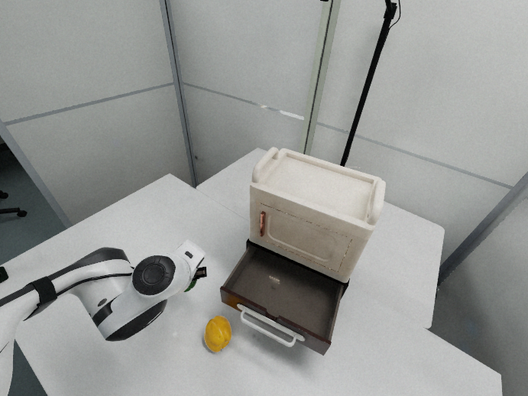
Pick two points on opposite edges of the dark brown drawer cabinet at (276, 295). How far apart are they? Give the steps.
Real size ≈ 33.4 cm
Edges: (228, 276), (336, 319)
Apparent size = √((336 - 228)² + (319 - 276)²) = 116 px
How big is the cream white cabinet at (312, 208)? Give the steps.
Real size ≈ 33.9 cm
Edges: (251, 181), (371, 234)
Apparent size = √((371 - 251)² + (234 - 181)²) = 131 px
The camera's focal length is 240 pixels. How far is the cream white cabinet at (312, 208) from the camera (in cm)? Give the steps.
Distance from the camera = focal length · real size / apparent size = 240 · 33.9 / 131 = 62.1 cm
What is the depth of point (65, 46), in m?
1.165
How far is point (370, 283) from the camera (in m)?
0.958
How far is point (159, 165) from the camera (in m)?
1.900
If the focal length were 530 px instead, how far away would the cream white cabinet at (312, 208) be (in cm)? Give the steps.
Distance from the camera = focal length · real size / apparent size = 530 · 33.9 / 131 = 137.2 cm
